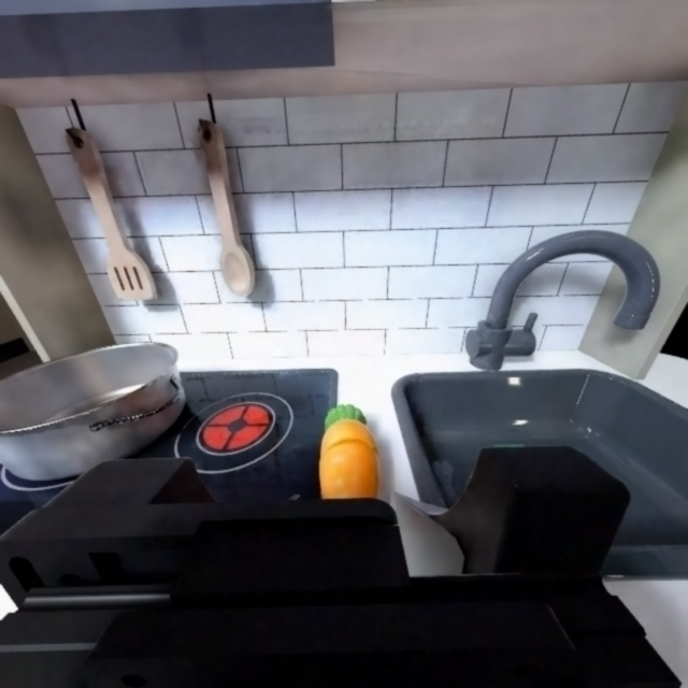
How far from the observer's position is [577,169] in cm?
24.2

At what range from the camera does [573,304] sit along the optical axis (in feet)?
0.980

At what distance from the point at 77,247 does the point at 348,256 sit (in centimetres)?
29.3

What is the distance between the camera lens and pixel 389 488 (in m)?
0.162

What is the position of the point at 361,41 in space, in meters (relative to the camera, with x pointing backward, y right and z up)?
(-0.157, 0.011, 0.187)

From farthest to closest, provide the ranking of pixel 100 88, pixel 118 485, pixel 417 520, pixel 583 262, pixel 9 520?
pixel 583 262, pixel 100 88, pixel 9 520, pixel 417 520, pixel 118 485

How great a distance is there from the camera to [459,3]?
0.132 metres

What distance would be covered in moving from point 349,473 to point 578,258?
0.331 metres

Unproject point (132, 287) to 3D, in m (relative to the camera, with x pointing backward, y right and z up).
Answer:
(-0.272, -0.226, 0.060)

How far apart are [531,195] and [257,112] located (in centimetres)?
27.0

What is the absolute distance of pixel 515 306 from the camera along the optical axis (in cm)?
30.0

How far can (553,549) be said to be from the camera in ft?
0.152

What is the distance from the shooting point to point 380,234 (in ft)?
0.879

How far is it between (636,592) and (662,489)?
168 mm

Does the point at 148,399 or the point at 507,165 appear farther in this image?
the point at 507,165

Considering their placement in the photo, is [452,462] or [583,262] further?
[583,262]

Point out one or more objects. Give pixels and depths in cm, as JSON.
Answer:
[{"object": "wooden slotted spatula", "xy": [127, 280], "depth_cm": 26.7}, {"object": "orange toy carrot", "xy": [354, 472], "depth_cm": 13.4}, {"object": "grey faucet", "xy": [490, 341], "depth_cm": 27.2}, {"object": "tap spout", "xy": [644, 262], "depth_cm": 21.2}, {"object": "wooden spoon", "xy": [231, 261], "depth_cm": 26.1}, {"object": "silver metal pot", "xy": [86, 428], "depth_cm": 15.8}]

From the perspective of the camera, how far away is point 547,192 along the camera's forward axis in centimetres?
25.0
